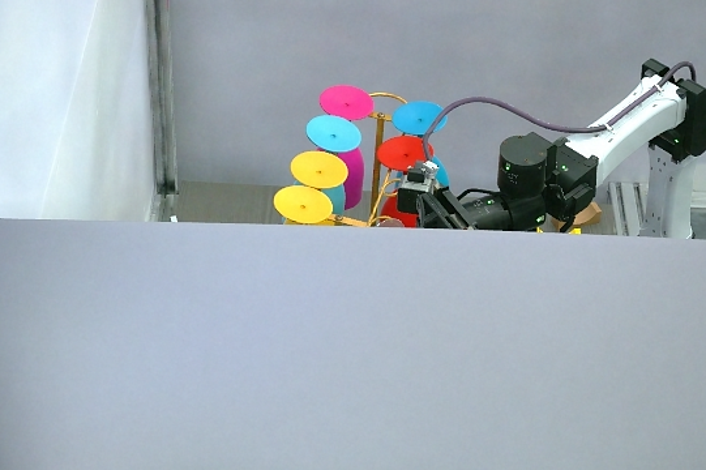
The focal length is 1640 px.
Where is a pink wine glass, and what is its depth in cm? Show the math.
Position in the image: (355, 105)
Edges: (321, 95), (373, 109)
Span in pixels = sqrt((373 - 321)^2 + (109 - 95)^2) = 54 px
Actual span: about 7.5 cm
Distance from the camera = focal length * actual span / span in pixels = 1640 * 7.5 / 54 = 227.8 cm
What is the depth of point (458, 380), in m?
1.276
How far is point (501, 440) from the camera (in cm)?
132.0
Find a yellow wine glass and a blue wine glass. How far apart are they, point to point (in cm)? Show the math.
Yellow wine glass: pixel (308, 174), depth: about 214.0 cm
Blue wine glass: pixel (320, 128), depth: about 221.1 cm
Difference in the image plane: about 6.6 cm
Depth difference = 221.1 - 214.0 = 7.1 cm
Distance = sqrt(difference in the image plane^2 + depth difference^2) = sqrt(6.6^2 + 7.1^2) = 9.7 cm
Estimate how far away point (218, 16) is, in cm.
249.7
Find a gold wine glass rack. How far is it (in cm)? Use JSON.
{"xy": [343, 221], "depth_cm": 209.0}
